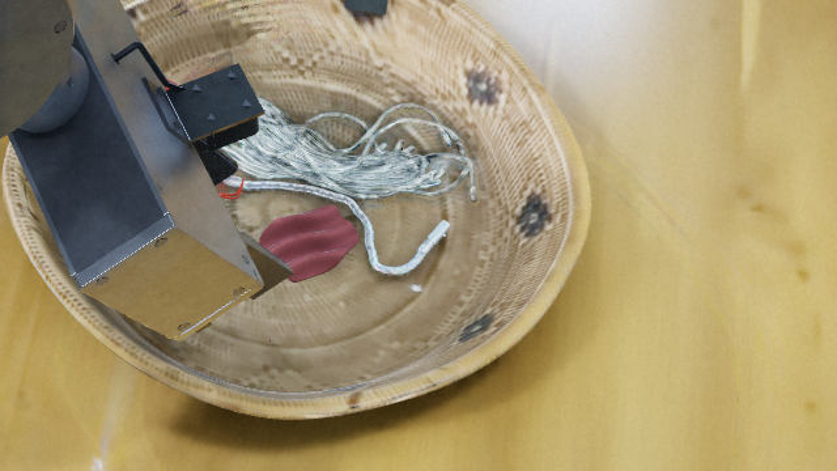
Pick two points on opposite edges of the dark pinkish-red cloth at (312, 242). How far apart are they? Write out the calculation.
Actual size ≈ 3.6 cm
Endpoints: (291, 216), (333, 268)
Apparent size = √((333 - 291)² + (268 - 216)²) = 67 px
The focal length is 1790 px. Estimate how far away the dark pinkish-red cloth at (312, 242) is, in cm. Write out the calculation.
Depth = focal length · actual size / apparent size = 1790 · 3.6 / 67 = 96.2 cm
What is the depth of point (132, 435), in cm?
90.3
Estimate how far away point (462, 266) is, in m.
0.962
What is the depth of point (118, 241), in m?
0.657
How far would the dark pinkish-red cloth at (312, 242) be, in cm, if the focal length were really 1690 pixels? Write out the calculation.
Depth = focal length · actual size / apparent size = 1690 · 3.6 / 67 = 90.8 cm
